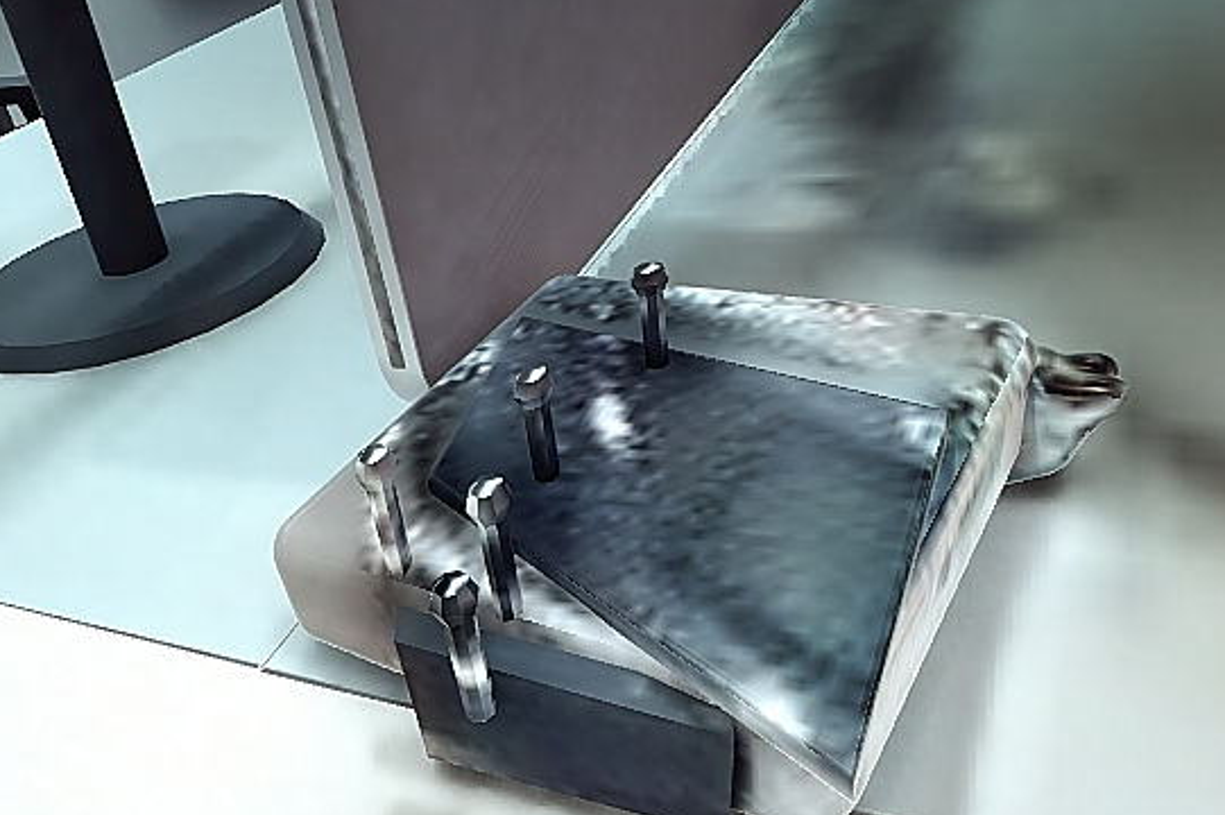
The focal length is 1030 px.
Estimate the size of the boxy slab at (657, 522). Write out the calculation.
Real span ~ 14.4 cm
Opposite edges: (369, 445), (950, 601)
Apparent span = sqrt((950 - 369)**2 + (601 - 445)**2) = 602 px
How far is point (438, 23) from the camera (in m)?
0.319
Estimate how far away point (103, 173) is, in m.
0.543
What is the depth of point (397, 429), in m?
0.321
